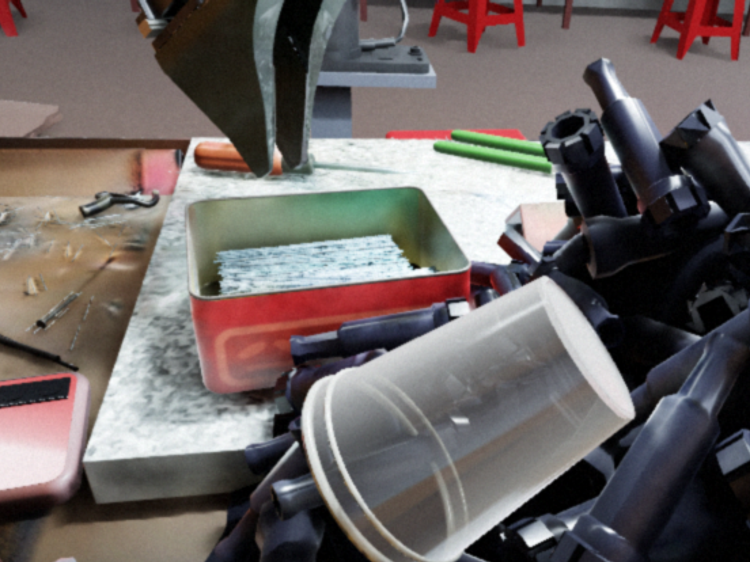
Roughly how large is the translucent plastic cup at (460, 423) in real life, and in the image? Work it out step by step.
Real size ≈ 8.5 cm
Opposite edges: (330, 511), (596, 333)
Size in the image = √((596 - 330)² + (511 - 333)²) = 320 px
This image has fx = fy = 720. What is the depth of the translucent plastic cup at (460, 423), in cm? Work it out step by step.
Distance from the camera = focal length · real size / size in the image = 720 · 8.5 / 320 = 19.1 cm
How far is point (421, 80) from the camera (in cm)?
72.7
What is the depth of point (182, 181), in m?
0.50
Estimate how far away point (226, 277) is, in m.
0.36
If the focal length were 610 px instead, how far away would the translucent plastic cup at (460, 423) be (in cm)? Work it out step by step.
Distance from the camera = focal length · real size / size in the image = 610 · 8.5 / 320 = 16.2 cm
